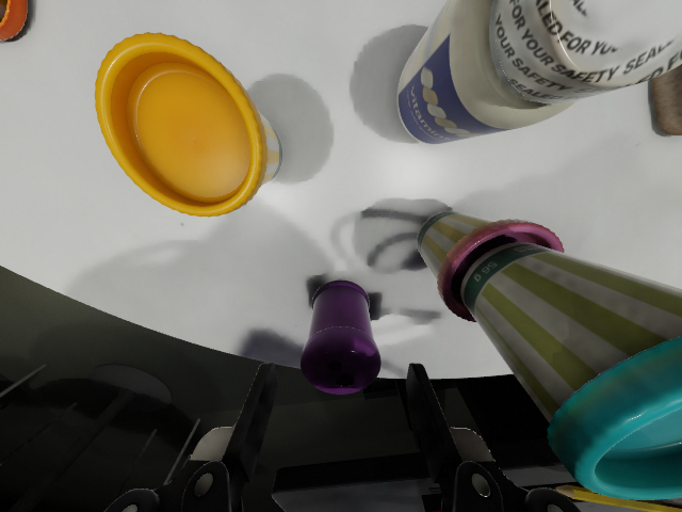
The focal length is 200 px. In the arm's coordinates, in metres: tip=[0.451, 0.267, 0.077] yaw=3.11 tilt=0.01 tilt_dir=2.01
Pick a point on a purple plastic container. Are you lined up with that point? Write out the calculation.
Purple plastic container: at (346, 297)
Where the gripper would land: (341, 331)
Offset right in the image ≈ 0.004 m
Offset up in the image ≈ 0.021 m
Image right, in the arm's axes = (cos(yaw), sin(yaw)) = (cos(3.11), sin(3.11)) = (-1.000, 0.032)
Image up, in the arm's axes = (-sin(yaw), cos(yaw)) = (-0.032, -1.000)
Move = offset right × image right + offset up × image up = 0.004 × (-1.000, 0.032) + 0.021 × (-0.032, -1.000) = (-0.005, -0.021) m
Goal = tip + move = (0.451, 0.267) + (-0.005, -0.021) = (0.446, 0.246) m
Distance to move = √((-0.005)² + (-0.021)²) = 0.022 m
Lined up (within 0.02 m)? 0.022 ≥ 0.02, so no
